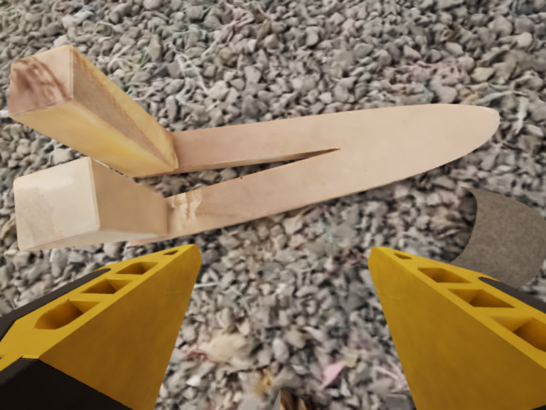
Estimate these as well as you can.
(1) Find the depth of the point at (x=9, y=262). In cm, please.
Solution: around 22.5 centimeters
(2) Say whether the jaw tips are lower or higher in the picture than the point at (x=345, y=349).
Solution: higher
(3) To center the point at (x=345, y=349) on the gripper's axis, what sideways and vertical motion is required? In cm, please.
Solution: right: 7.1 centimeters, down: 15.3 centimeters
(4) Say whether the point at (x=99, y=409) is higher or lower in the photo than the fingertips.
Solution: lower
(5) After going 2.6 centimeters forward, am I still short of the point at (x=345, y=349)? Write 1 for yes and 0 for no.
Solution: 0
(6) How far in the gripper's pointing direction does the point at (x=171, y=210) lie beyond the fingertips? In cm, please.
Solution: around 9.5 centimeters
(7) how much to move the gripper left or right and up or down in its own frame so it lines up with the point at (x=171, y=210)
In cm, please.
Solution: left: 12.7 centimeters, down: 3.8 centimeters
